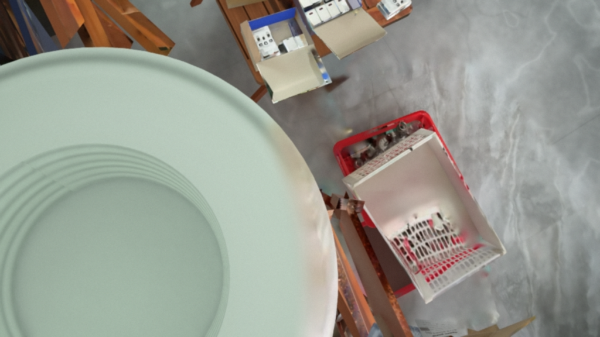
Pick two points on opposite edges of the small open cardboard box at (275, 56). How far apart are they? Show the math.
Physical span: about 14.8 cm
Edge pixels: (254, 67), (312, 40)
Apparent span = sqrt((312 - 254)^2 + (67 - 40)^2) = 64 px
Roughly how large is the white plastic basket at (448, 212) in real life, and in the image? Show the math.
Physical span: about 44.3 cm
Edge pixels: (385, 151), (467, 277)
Apparent span = sqrt((467 - 385)^2 + (277 - 151)^2) = 150 px
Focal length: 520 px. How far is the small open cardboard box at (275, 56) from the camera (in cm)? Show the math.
Depth = focal length * physical span / apparent span = 520 * 14.8 / 64 = 120.2 cm
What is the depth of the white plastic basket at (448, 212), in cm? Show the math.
Depth = focal length * physical span / apparent span = 520 * 44.3 / 150 = 153.6 cm
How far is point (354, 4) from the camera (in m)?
1.235
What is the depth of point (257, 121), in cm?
64.0
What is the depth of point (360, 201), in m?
0.952
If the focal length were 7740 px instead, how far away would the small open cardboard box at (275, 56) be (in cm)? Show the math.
Depth = focal length * physical span / apparent span = 7740 * 14.8 / 64 = 1789.9 cm
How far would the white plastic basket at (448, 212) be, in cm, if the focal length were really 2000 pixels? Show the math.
Depth = focal length * physical span / apparent span = 2000 * 44.3 / 150 = 590.7 cm
